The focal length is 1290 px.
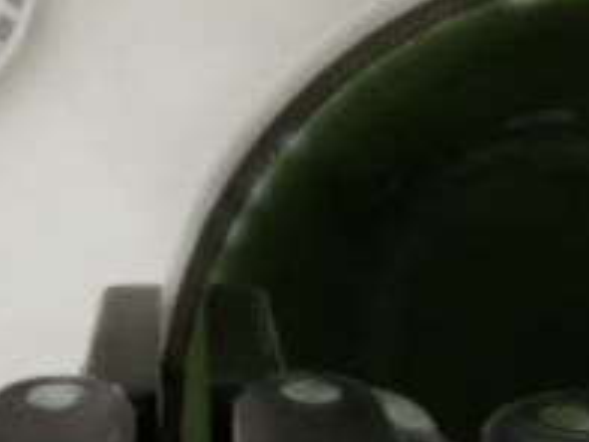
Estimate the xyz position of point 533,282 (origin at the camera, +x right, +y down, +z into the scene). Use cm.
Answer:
(3.9, 1.0, 21.9)

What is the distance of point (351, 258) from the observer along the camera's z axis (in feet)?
0.717

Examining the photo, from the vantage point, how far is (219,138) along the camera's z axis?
24.8cm

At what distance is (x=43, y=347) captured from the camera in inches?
9.86

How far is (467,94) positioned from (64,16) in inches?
3.44

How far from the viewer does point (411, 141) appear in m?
0.213

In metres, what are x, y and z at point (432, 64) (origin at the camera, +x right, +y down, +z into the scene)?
(0.021, -0.024, 0.199)

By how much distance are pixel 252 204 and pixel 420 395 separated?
5.3cm

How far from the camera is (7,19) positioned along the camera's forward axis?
235mm

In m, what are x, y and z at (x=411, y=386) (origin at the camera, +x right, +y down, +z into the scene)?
(0.019, 0.028, 0.221)

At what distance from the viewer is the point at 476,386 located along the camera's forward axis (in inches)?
8.68

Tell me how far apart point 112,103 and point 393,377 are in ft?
0.256

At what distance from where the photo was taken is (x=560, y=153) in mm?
217

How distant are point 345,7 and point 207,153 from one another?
1.51 inches

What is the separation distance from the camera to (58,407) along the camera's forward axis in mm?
96

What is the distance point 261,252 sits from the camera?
19.9 centimetres
